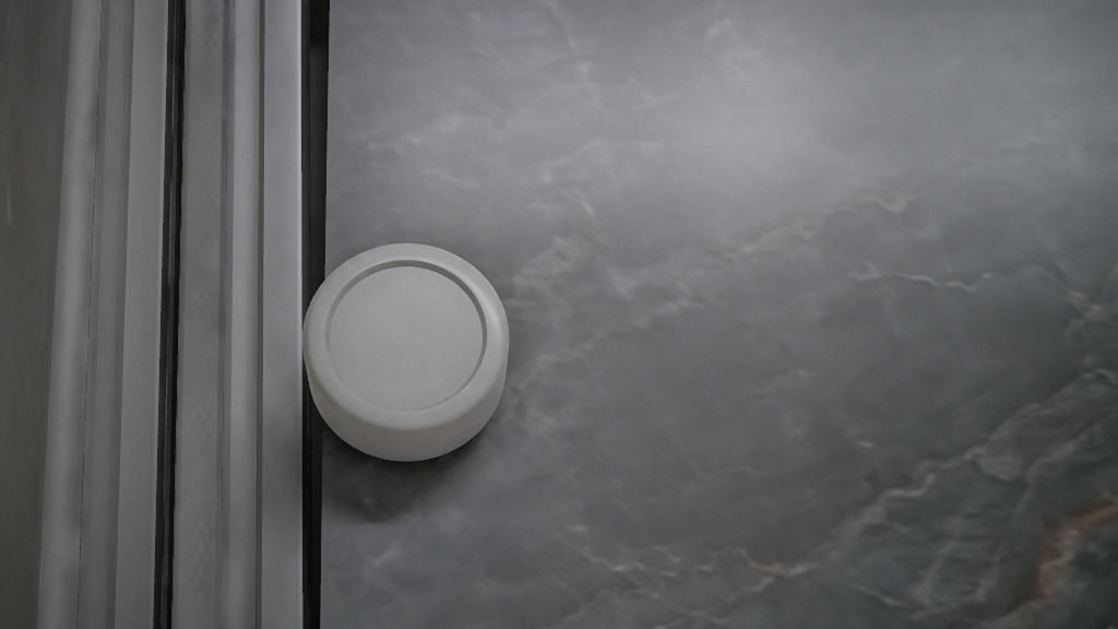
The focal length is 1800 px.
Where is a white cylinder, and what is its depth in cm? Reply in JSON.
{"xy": [423, 359], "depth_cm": 39.9}
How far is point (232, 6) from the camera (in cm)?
47.3
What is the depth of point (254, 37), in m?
0.47
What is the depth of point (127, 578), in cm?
44.5
